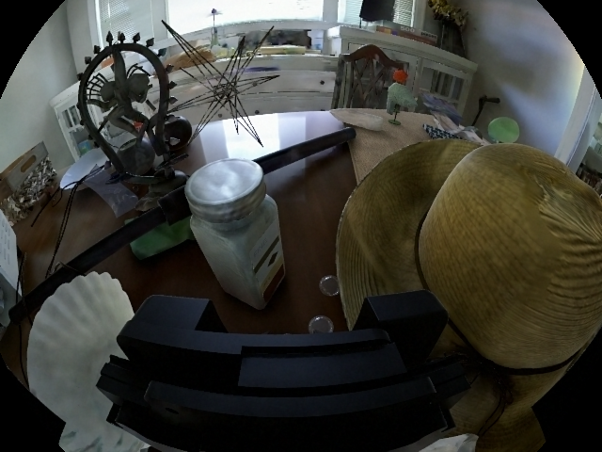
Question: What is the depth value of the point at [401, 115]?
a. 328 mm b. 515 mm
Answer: b. 515 mm

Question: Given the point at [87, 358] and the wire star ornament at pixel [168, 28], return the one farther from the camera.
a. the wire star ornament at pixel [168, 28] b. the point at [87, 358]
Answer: a. the wire star ornament at pixel [168, 28]

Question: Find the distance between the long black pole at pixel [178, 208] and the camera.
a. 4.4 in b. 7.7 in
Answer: b. 7.7 in

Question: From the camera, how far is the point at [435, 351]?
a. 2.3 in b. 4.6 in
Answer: b. 4.6 in

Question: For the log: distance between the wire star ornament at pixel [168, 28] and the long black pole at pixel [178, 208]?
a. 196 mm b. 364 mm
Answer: a. 196 mm

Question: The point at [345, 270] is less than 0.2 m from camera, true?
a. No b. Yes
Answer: b. Yes

